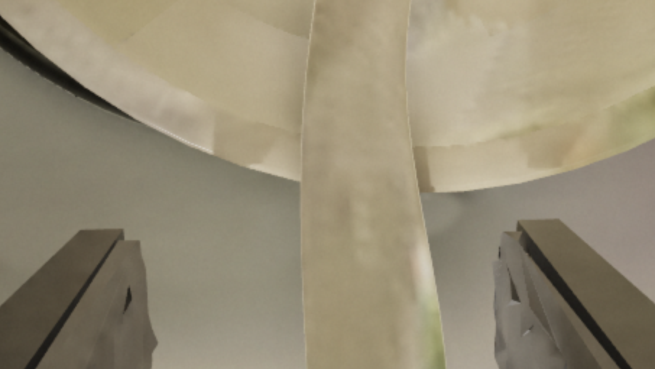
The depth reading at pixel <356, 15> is 10 centimetres.
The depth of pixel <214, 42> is 11 centimetres.
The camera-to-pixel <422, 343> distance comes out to 9 centimetres.
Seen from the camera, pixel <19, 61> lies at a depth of 14 centimetres.
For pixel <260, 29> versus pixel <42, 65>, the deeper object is pixel <42, 65>.
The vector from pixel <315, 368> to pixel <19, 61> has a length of 10 centimetres.
